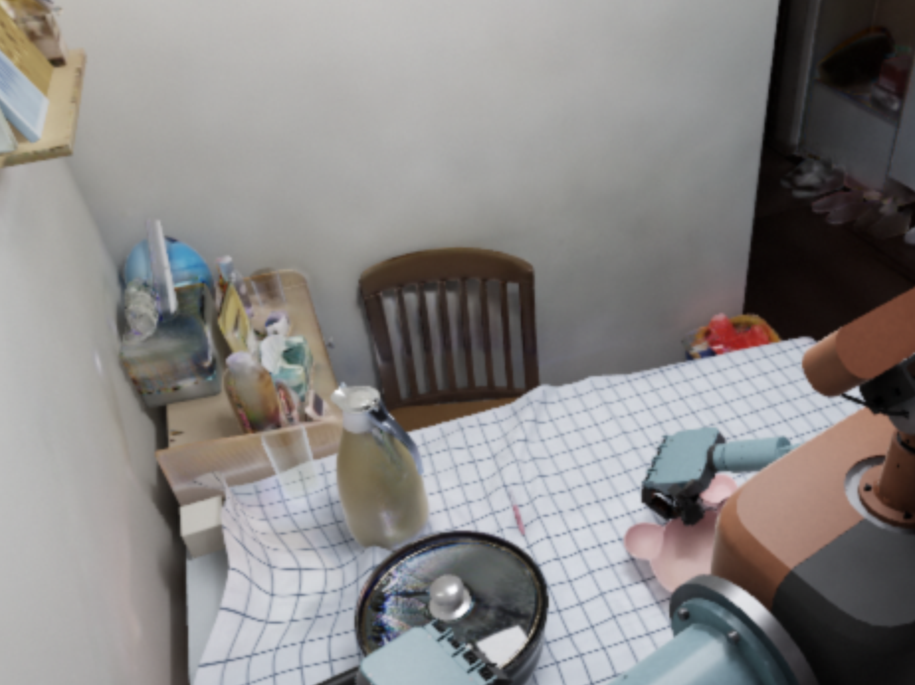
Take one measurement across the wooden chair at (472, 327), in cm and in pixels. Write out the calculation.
Physical span ≈ 42.9 cm
Opposite edges: (374, 350), (534, 314)
Apparent span = √((534 - 374)² + (350 - 314)²) = 164 px
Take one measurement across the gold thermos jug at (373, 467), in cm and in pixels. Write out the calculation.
Physical span ≈ 14.2 cm
Opposite edges: (336, 474), (421, 460)
Apparent span = √((421 - 336)² + (474 - 460)²) = 86 px
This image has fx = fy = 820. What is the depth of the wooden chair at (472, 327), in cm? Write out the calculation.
Depth = focal length × physical span / apparent span = 820 × 42.9 / 164 = 214.5 cm
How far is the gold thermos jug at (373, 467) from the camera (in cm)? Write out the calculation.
Depth = focal length × physical span / apparent span = 820 × 14.2 / 86 = 135.4 cm
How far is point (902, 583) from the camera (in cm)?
62.0
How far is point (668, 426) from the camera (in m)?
1.58
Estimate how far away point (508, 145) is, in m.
1.97
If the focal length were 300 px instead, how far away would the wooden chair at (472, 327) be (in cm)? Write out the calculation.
Depth = focal length × physical span / apparent span = 300 × 42.9 / 164 = 78.5 cm
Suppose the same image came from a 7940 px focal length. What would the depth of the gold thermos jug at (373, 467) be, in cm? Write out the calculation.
Depth = focal length × physical span / apparent span = 7940 × 14.2 / 86 = 1311.0 cm
